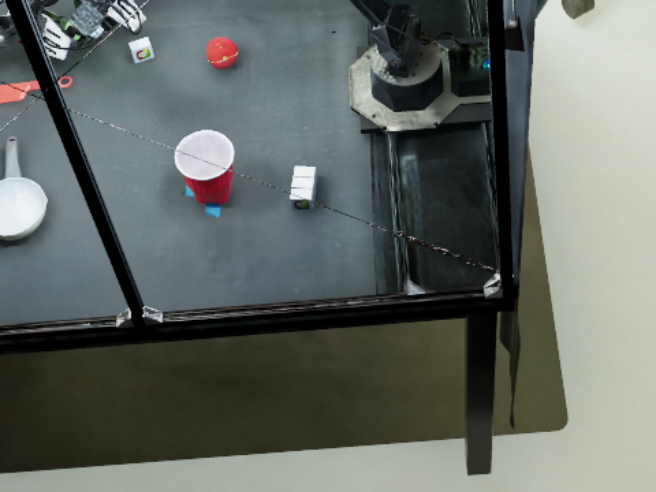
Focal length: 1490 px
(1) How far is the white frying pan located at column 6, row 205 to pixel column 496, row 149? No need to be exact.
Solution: 1.0 m
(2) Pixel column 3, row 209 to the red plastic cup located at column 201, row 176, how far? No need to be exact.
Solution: 0.4 m
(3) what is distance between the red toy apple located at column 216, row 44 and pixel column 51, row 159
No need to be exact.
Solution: 0.4 m
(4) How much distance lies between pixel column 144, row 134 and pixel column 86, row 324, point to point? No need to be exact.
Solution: 0.4 m
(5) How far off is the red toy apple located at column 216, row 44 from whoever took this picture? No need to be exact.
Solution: 2.7 m
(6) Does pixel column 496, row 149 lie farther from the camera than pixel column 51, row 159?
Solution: No
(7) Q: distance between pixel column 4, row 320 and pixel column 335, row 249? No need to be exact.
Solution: 0.6 m
